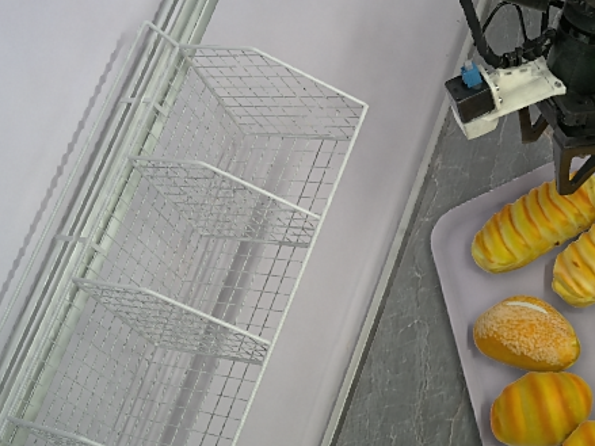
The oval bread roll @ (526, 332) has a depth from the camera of 102.1cm.
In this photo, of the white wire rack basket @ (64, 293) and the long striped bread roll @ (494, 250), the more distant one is the long striped bread roll.
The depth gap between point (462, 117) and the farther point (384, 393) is 20.5cm.
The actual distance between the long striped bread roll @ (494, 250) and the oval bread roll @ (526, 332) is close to 10.4cm.
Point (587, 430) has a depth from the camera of 92.2cm.
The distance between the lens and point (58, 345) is 84.0cm.
